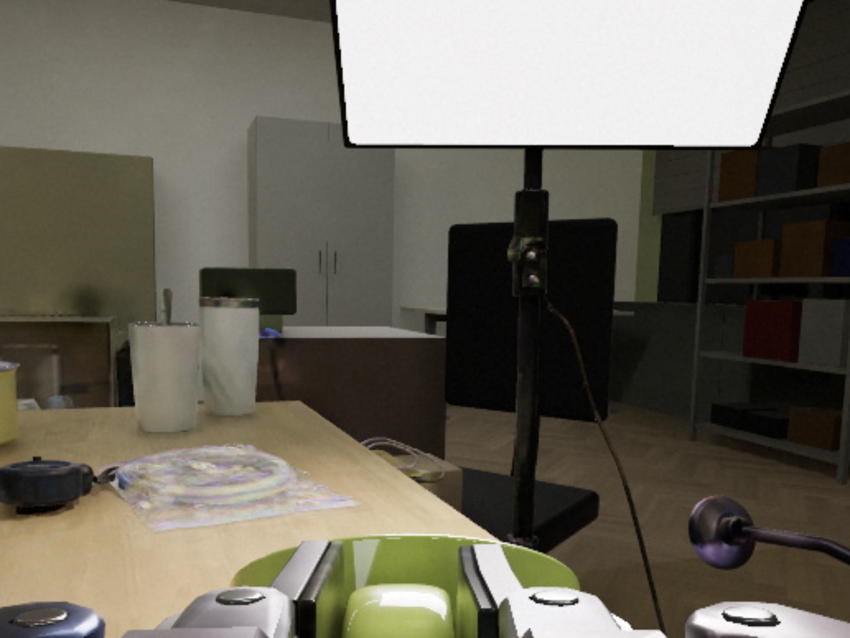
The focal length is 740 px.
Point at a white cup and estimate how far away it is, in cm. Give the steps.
Position in the image: (165, 348)
Edges: (164, 324), (164, 433)
Size in the image = 433 - 324 = 109 px
True size ≈ 12.8 cm
Depth = focal length × true size / size in the image = 740 × 12.8 / 109 = 86.9 cm
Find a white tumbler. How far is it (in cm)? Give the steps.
Position in the image: (224, 368)
Edges: (228, 301), (228, 416)
Size in the image = 416 - 301 = 115 px
True size ≈ 15.5 cm
Depth = focal length × true size / size in the image = 740 × 15.5 / 115 = 99.7 cm
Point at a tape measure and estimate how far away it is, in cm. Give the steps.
Position in the image: (25, 482)
Edges: (55, 459), (55, 511)
Size in the image = 511 - 459 = 52 px
True size ≈ 4.2 cm
Depth = focal length × true size / size in the image = 740 × 4.2 / 52 = 59.8 cm
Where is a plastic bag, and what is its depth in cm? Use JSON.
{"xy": [246, 472], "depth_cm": 62.6}
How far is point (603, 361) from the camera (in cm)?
164.6
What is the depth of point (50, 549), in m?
0.487
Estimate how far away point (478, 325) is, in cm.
181.7
